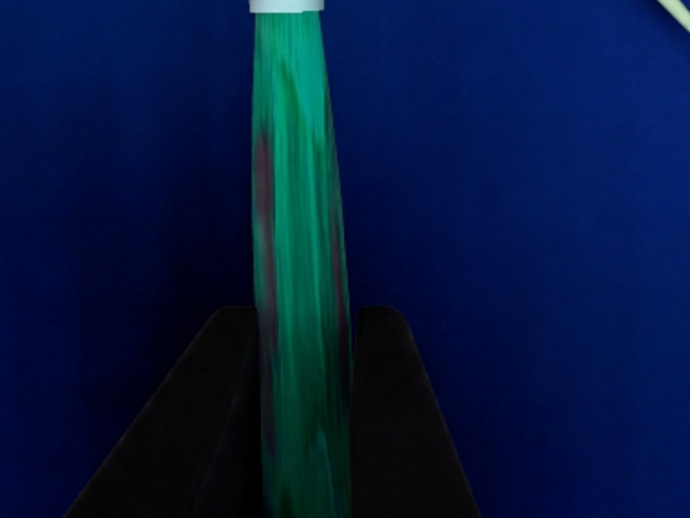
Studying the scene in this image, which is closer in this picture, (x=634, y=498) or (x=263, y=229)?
(x=263, y=229)

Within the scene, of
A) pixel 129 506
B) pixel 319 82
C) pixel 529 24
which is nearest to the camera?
pixel 129 506

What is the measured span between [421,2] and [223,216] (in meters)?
0.038

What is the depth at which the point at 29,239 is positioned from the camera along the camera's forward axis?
18.3 centimetres

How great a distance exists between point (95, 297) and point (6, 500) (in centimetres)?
3.3

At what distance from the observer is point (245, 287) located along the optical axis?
0.183 meters

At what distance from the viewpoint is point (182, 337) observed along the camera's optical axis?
0.186 meters

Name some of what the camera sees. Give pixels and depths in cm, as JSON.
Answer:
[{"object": "green paper umbrella pick", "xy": [277, 0], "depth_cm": 10.0}]

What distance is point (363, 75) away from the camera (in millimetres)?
173

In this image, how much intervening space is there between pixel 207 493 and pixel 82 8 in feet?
0.338

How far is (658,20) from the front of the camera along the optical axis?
168 millimetres

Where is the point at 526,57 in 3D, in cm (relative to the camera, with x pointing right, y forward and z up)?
(2.2, 17.0, 2.5)

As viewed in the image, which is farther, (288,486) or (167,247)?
(167,247)

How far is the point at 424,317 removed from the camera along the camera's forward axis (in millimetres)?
182

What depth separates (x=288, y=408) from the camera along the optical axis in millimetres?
107

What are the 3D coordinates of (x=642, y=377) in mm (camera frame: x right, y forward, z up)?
(39, 182, -16)

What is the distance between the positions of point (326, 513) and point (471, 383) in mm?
78

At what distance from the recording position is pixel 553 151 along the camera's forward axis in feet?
0.569
